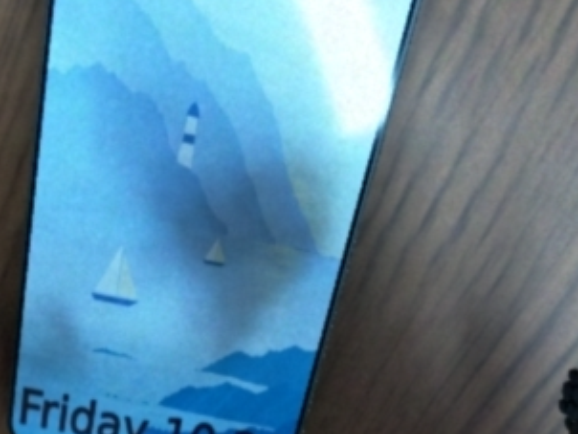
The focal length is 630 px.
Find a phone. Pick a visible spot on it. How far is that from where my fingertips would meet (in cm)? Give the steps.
Where the fingertips would meet: at (264, 405), depth ≈ 9.4 cm
Phone: at (228, 23), depth ≈ 13.0 cm
Ahead = object depth - fingertip depth = 13.0 - 9.4 = 3.6 cm
Right of the fingertips ≈ -0.7 cm
Down from the fingertips ≈ -7.0 cm
Straight-line distance = sqrt(ahead^2 + right^2 + down^2) = sqrt(3.6^2 + (-0.7)^2 + (-7.0)^2) = 7.9 cm
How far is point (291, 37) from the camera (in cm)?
13.1
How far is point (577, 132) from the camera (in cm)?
14.5
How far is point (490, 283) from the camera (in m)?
0.157
